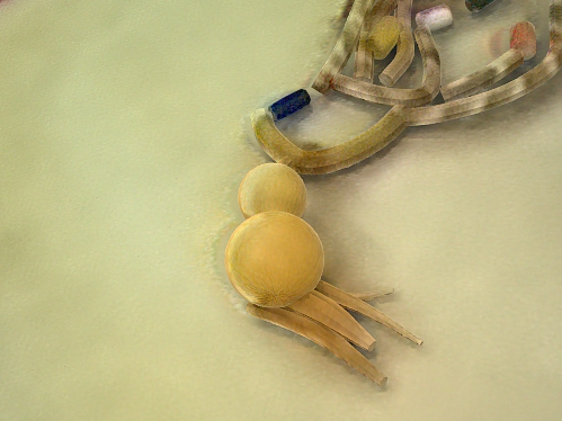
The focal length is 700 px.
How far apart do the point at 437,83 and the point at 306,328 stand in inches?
3.36

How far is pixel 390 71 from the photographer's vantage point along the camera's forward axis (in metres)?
0.217

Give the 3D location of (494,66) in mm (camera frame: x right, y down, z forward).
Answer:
(62, -42, 201)

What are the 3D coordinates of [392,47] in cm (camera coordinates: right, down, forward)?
(3.6, -5.3, 22.7)

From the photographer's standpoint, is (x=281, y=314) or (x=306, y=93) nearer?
(x=281, y=314)

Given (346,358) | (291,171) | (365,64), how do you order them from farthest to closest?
(365,64)
(291,171)
(346,358)

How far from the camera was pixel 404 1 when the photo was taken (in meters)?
0.237

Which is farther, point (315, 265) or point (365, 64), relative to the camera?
point (365, 64)

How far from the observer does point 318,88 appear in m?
0.226

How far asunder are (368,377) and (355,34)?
115mm

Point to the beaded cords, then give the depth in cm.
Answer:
(288, 251), 16.9 cm

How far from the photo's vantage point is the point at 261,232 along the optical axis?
0.171 m

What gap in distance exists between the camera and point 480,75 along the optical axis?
0.201m

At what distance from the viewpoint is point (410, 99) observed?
205mm

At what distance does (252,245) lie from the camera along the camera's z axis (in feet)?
0.558

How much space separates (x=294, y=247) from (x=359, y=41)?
0.089 meters

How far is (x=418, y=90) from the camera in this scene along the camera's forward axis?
0.205m
